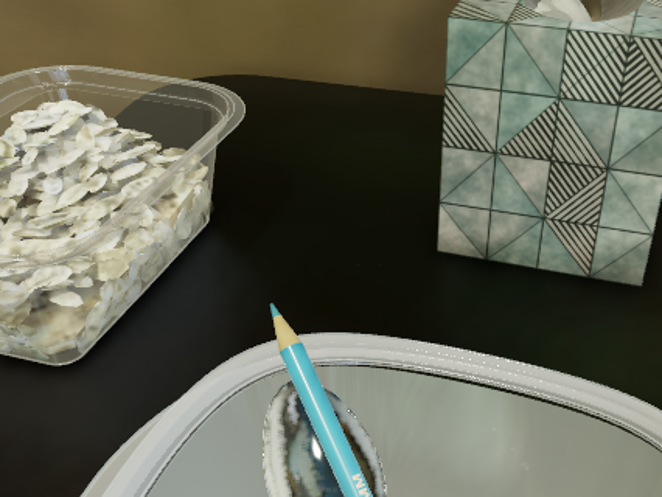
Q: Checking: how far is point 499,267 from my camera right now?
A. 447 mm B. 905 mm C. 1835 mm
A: A
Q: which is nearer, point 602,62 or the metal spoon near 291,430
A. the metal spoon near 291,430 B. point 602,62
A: A
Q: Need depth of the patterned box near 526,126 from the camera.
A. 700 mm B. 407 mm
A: B
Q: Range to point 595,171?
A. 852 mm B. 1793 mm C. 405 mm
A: C
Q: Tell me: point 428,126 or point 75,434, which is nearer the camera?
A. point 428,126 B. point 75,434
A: B
